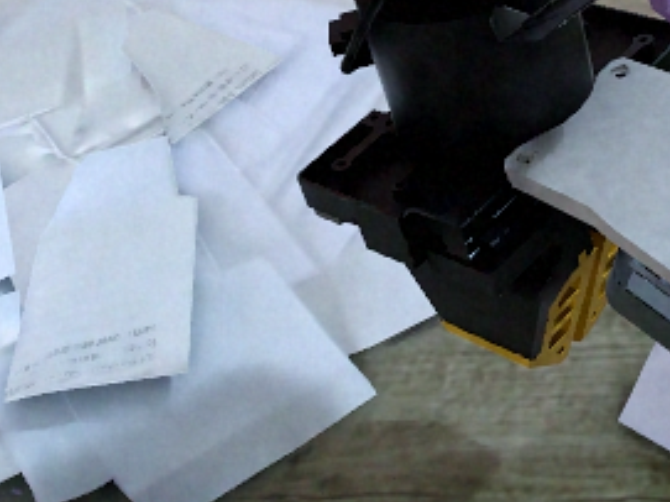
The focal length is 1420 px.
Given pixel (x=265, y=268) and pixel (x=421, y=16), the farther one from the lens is pixel (x=265, y=268).
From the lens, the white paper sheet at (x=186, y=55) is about 69 cm away.
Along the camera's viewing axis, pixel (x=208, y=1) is 73 cm out.
